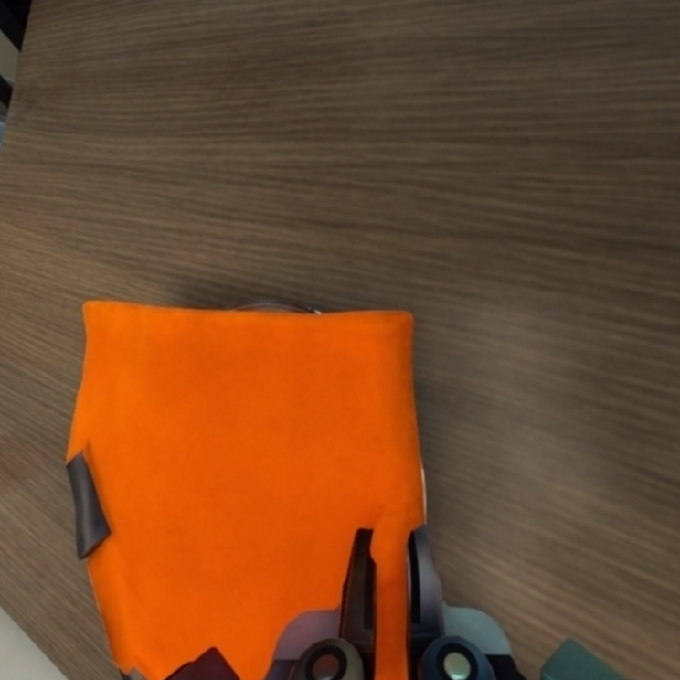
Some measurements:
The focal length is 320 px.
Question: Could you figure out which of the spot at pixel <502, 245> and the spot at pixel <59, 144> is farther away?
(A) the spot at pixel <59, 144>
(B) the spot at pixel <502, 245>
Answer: A

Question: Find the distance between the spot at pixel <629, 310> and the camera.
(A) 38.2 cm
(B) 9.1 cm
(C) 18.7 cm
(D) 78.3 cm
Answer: B

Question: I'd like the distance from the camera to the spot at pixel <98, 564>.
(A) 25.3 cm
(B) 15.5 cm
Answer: B

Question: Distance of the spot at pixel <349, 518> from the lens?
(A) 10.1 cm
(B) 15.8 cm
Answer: A

